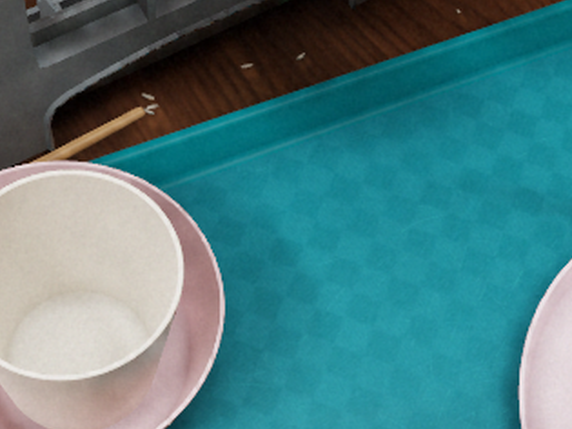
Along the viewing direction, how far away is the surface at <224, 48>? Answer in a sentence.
It's about 23.4in away.

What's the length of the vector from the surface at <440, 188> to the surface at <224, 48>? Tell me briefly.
roughly 4.6in

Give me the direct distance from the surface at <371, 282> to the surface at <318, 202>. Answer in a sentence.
They're about 1.7in apart.

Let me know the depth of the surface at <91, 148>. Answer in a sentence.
I'd say 22.2in.

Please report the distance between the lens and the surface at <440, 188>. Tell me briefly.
Close to 22.2in.

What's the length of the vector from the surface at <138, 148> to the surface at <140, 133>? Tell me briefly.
Roughly 1.1in.

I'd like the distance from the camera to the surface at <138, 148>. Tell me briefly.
Depth: 21.4in.

